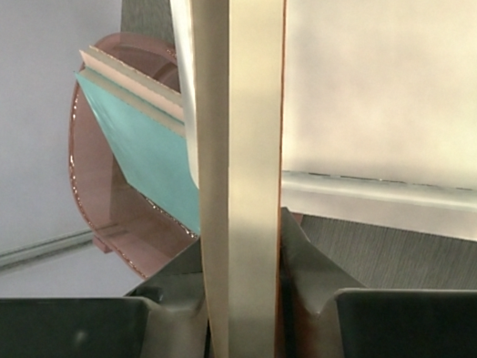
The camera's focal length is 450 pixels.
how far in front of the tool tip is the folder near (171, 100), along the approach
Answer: Approx. 31.0 centimeters.
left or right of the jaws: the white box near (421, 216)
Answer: The white box near (421, 216)? right.
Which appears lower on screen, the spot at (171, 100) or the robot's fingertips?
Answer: The robot's fingertips are lower in the picture.
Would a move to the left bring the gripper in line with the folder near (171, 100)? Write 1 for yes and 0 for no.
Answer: 1
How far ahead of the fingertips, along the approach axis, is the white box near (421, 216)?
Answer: That'd be 4.8 centimeters.
